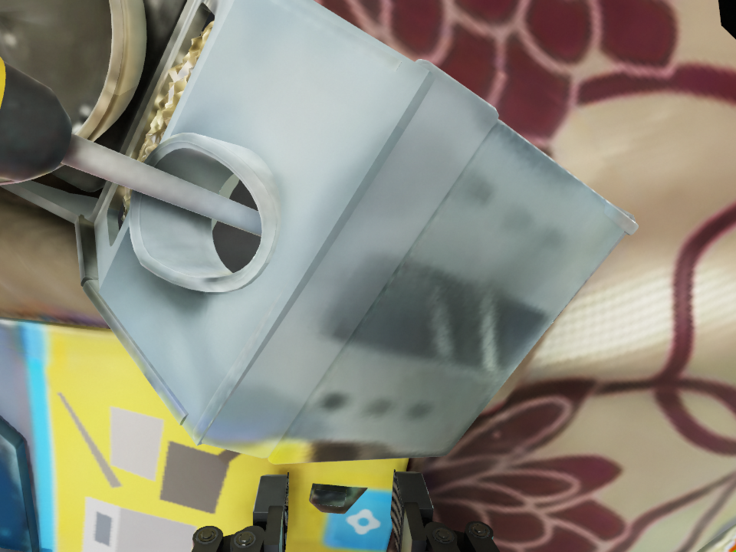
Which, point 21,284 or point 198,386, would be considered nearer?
point 198,386

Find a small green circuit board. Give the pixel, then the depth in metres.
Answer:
(324,497), 0.182 metres

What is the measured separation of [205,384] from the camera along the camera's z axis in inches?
3.49

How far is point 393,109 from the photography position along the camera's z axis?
71mm

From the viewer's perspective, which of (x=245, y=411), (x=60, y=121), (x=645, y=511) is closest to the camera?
(x=60, y=121)

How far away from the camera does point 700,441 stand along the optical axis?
0.20 meters

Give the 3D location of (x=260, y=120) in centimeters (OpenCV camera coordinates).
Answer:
(-1.7, -2.4, 8.3)

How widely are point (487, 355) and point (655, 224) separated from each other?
79 mm

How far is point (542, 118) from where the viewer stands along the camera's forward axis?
0.14 meters

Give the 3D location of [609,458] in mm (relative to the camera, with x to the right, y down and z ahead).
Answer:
(87, 66, 195)

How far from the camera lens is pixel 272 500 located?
149mm

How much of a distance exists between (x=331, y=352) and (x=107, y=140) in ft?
0.27

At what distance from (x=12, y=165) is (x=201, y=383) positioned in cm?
4.5

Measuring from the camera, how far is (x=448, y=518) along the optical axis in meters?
0.20

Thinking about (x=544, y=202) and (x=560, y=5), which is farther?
(x=560, y=5)

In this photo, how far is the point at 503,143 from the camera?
3.07 inches

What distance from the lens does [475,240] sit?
88 millimetres
